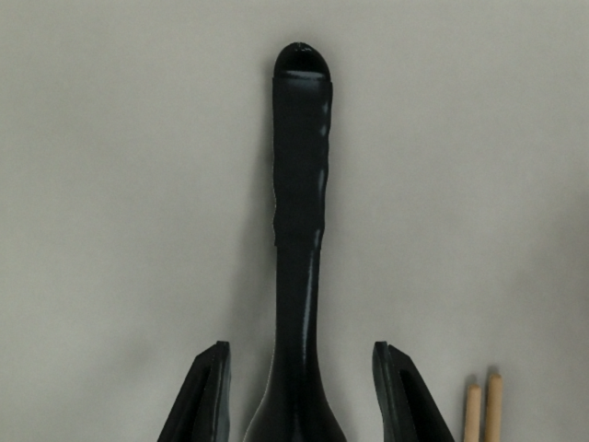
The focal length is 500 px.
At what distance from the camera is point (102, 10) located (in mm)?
152

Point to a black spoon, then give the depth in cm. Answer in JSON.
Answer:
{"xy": [305, 406], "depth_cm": 13.6}

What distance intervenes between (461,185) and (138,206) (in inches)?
4.02

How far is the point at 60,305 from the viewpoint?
0.161 metres

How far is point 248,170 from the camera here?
0.516 ft

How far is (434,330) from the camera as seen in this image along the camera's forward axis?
0.536 ft

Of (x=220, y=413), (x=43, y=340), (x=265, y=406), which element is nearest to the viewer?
(x=220, y=413)

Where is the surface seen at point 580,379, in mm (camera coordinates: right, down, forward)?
(94, 52, 166)

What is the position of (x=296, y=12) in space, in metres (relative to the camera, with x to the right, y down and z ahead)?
(0.001, -0.063, 0.153)

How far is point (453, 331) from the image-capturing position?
164 mm

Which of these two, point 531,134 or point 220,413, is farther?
point 531,134

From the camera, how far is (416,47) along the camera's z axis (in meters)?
0.154

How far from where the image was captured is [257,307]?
0.162 metres

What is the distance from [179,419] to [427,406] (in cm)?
5.3

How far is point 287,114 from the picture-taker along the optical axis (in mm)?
150

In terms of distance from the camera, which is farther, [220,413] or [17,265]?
[17,265]

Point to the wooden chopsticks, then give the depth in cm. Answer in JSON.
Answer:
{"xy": [492, 399], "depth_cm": 16.1}

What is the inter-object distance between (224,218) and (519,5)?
112 millimetres

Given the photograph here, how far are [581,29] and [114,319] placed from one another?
17.2cm
